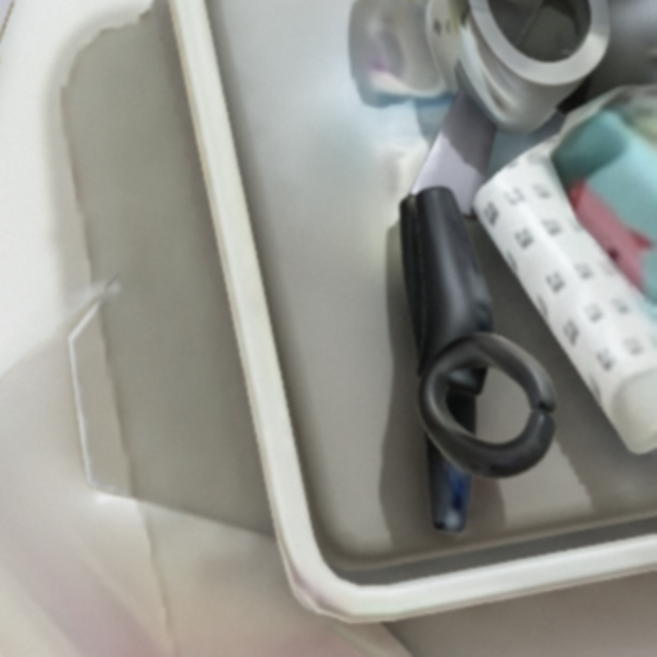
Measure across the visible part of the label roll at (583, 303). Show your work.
Real size ≈ 3.5 cm
Endpoints: (547, 324), (628, 278)
Size in pixels = √((628 − 547)² + (324 − 278)²) = 93 px
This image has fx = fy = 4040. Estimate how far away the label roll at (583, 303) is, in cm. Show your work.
Distance = focal length × real size / size in pixels = 4040 × 3.5 / 93 = 152.0 cm
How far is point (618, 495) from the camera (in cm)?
148.7
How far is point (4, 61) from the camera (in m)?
1.52
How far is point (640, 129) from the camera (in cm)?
146.3
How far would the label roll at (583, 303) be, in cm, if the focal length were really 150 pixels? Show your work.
Distance = focal length × real size / size in pixels = 150 × 3.5 / 93 = 5.6 cm
